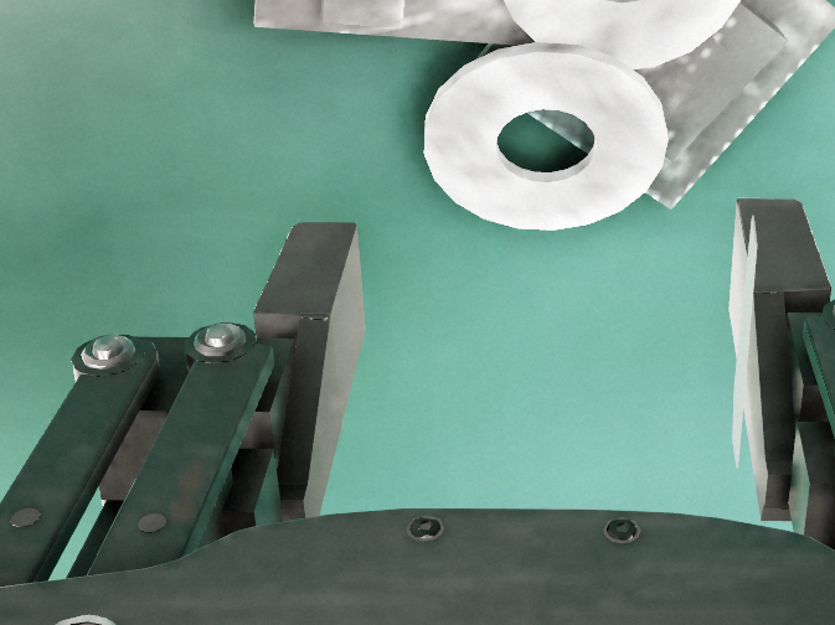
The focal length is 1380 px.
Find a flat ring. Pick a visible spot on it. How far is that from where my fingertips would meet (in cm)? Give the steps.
Where the fingertips would meet: pixel (545, 278), depth: about 16.0 cm
Flat ring: pixel (506, 87), depth: about 18.4 cm
Forward = object depth - fingertip depth = 18.4 - 16.0 = 2.4 cm
Right of the fingertips: about -0.6 cm
Down from the fingertips: about -2.5 cm
Straight-line distance = sqrt(forward^2 + right^2 + down^2) = sqrt(2.4^2 + (-0.6)^2 + (-2.5)^2) = 3.5 cm
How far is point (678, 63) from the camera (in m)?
0.189
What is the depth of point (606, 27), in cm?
18.1
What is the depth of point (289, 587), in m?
0.100
